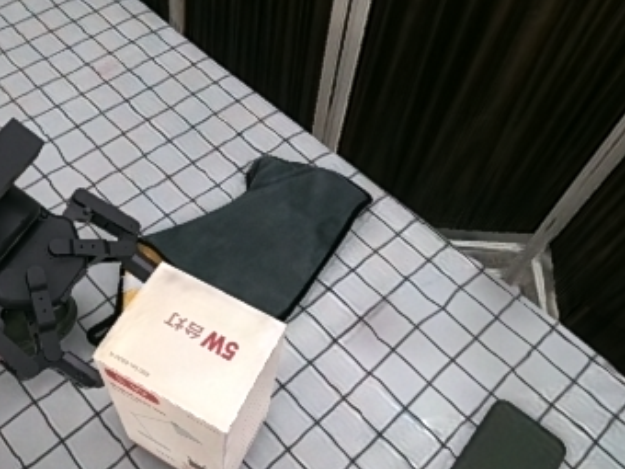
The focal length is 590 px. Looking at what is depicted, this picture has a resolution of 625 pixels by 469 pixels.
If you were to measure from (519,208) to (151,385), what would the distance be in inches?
42.97

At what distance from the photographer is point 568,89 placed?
101.8 centimetres

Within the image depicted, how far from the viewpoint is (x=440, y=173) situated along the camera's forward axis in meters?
1.19

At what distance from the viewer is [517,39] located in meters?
0.93

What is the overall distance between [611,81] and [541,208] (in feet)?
1.16

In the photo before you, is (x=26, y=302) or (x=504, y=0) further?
(x=504, y=0)

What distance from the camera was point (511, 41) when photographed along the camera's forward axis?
3.052 feet

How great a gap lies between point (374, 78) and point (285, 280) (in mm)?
481

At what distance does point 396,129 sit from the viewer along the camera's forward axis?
1083 millimetres

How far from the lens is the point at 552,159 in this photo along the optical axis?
1.17m

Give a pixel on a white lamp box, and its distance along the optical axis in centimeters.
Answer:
(197,383), 36.0 centimeters

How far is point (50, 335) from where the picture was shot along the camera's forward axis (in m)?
0.40

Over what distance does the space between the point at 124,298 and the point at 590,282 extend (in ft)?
2.96

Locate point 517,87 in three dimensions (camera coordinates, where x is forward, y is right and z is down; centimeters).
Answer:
(101.1, 32.7, -23.9)

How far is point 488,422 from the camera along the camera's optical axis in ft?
1.88

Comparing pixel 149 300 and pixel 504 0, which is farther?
pixel 504 0

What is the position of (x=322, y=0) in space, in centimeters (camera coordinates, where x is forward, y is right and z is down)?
(91.9, 0.9, -35.9)
